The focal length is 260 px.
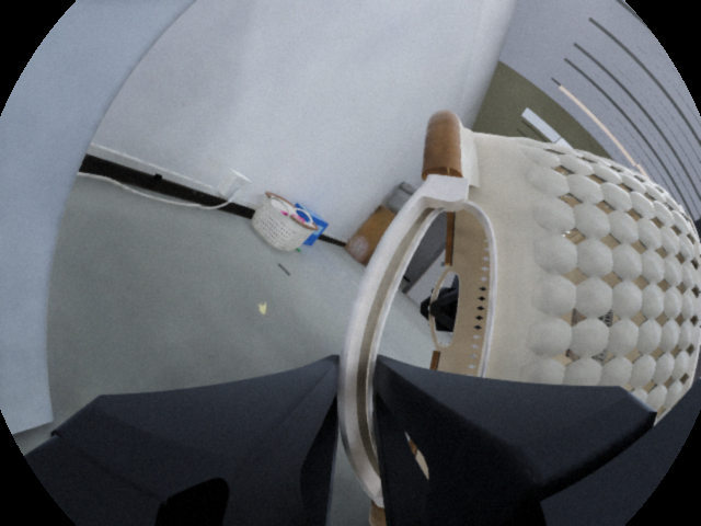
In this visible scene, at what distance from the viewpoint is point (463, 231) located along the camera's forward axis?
0.969 feet

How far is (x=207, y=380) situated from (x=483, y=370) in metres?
0.35

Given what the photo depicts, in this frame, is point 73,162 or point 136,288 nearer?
point 73,162

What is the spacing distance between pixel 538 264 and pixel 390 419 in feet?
0.20

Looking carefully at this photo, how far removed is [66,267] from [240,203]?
0.78m

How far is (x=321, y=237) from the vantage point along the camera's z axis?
2004mm

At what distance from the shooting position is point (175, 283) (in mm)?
401

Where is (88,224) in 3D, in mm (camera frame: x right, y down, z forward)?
(-461, -68, 291)

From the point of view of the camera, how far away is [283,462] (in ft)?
0.06

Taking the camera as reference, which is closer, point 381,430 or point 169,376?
point 381,430

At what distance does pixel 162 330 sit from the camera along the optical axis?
0.30 metres

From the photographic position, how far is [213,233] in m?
0.69

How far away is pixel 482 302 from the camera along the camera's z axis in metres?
0.30

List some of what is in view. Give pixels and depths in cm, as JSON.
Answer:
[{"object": "power strip cable", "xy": [233, 194], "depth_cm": 80.5}, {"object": "basket", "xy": [298, 227], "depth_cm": 97.9}]

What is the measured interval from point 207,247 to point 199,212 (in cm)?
21.1

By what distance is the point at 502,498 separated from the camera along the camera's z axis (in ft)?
0.04

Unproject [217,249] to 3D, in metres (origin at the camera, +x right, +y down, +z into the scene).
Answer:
(-0.354, -0.036, 0.635)

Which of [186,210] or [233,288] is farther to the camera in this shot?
[186,210]
